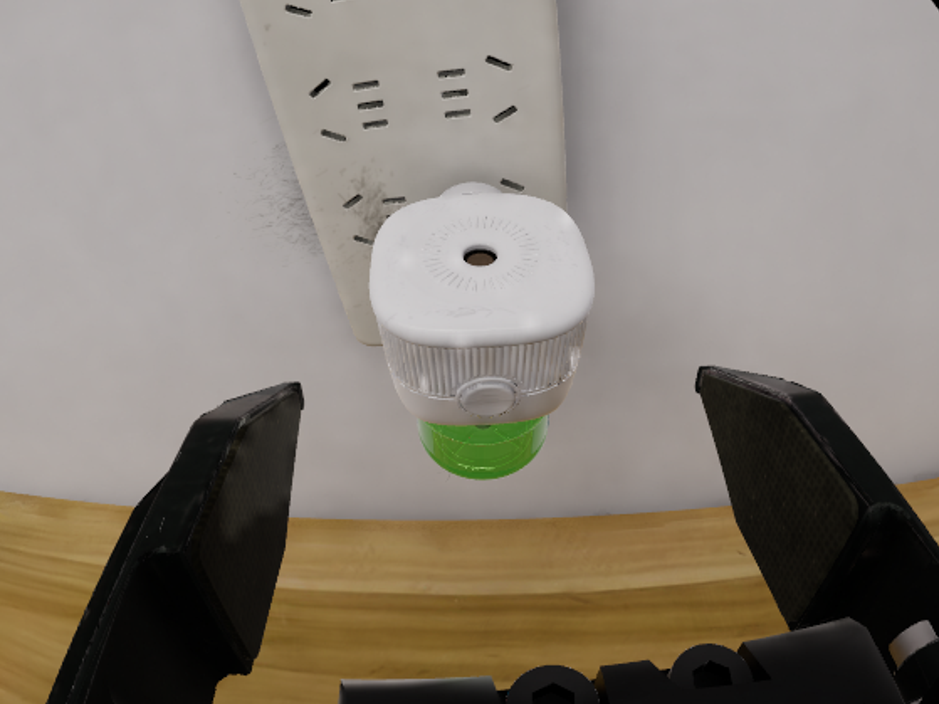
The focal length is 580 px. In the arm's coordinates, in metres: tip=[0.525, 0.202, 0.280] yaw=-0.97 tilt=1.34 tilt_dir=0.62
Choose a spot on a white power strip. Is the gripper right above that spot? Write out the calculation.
White power strip: pixel (367, 88)
Where the gripper would land: (521, 692)
Gap right in the image ≈ -0.028 m
Gap up in the image ≈ 0.093 m
Image right, in the arm's axes = (cos(yaw), sin(yaw)) = (cos(-0.97), sin(-0.97)) = (0.565, -0.825)
Image up, in the arm's axes = (-sin(yaw), cos(yaw)) = (0.825, 0.565)
Move = gap right · image right + gap up · image up = -0.028 · (0.565, -0.825) + 0.093 · (0.825, 0.565) = (0.061, 0.076) m
Target = tip + move = (0.525, 0.202) + (0.061, 0.076) = (0.586, 0.278) m
Distance to move = √(0.061² + 0.076²) = 0.097 m
Lined up (within 0.02 m)? 0.097 ≥ 0.02, so no
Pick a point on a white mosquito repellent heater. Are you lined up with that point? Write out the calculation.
White mosquito repellent heater: pixel (467, 358)
Where the gripper would land: (521, 692)
Gap right in the image ≈ -0.006 m
Gap up in the image ≈ 0.019 m
Image right, in the arm's axes = (cos(yaw), sin(yaw)) = (cos(-0.97), sin(-0.97)) = (0.565, -0.825)
Image up, in the arm's axes = (-sin(yaw), cos(yaw)) = (0.825, 0.565)
Move = gap right · image right + gap up · image up = -0.006 · (0.565, -0.825) + 0.019 · (0.825, 0.565) = (0.012, 0.016) m
Target = tip + move = (0.525, 0.202) + (0.012, 0.016) = (0.537, 0.218) m
Distance to move = √(0.012² + 0.016²) = 0.02000 m
Lined up (within 0.02 m)? 0.02000 ≥ 0.02, so no
